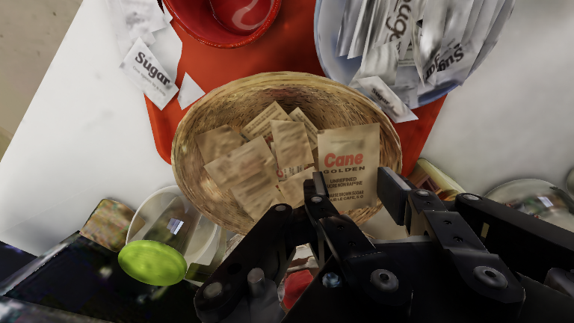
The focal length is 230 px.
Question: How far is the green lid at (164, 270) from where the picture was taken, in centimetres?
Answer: approximately 28.5 centimetres

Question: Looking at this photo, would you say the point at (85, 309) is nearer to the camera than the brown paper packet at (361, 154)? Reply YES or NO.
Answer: NO

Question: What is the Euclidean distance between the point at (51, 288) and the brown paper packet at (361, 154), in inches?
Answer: approximately 18.7 inches

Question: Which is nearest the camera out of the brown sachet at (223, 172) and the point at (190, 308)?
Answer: the brown sachet at (223, 172)

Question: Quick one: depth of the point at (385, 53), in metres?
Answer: approximately 0.192 metres

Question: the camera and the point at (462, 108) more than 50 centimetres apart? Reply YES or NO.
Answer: NO

